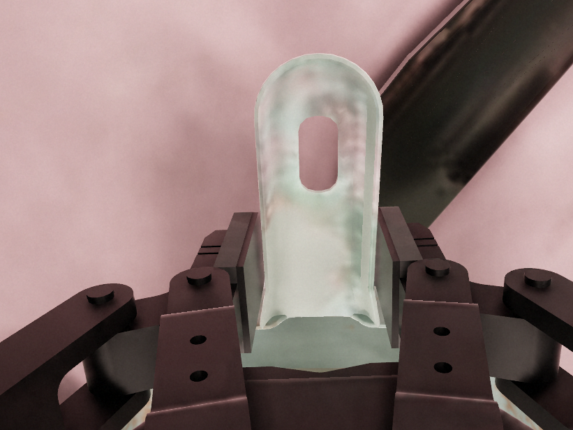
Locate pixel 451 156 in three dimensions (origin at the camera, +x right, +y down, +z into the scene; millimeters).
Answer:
(63, -23, 216)

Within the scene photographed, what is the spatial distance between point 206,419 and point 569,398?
2.90 inches

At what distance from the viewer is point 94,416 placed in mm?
109

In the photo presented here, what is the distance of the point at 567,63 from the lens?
20.2cm

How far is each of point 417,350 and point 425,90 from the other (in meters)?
0.146

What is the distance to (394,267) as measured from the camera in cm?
12.2

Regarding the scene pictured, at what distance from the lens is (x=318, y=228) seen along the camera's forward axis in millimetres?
150

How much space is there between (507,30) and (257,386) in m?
0.167

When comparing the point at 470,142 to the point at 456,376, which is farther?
the point at 470,142

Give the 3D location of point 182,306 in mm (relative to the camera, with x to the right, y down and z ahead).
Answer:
(-19, 17, 107)

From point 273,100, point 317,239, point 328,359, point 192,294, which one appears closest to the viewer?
point 192,294

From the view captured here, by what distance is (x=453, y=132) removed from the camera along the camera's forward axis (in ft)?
0.697

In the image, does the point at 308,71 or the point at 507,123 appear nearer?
the point at 308,71

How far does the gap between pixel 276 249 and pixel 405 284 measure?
43 mm

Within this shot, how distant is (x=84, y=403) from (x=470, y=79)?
16.5 cm

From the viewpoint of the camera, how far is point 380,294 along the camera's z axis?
14.5cm

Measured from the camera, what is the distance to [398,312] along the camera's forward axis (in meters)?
0.126

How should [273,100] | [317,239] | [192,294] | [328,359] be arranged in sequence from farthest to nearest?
[328,359] > [317,239] > [273,100] > [192,294]

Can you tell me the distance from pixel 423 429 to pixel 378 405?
17 mm

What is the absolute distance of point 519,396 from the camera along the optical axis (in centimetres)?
10.8

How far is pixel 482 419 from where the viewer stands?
0.063 m

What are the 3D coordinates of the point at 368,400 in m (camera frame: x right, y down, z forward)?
(0.012, 0.026, 0.080)
